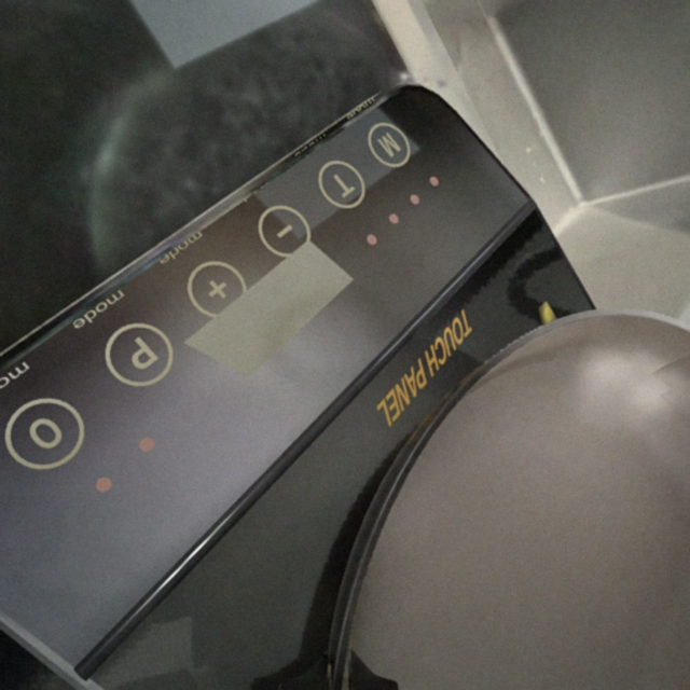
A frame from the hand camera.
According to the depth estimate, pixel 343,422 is 21 cm from the camera.
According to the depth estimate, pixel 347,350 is 22 cm from the camera.
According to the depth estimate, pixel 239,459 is 19 cm from the camera.
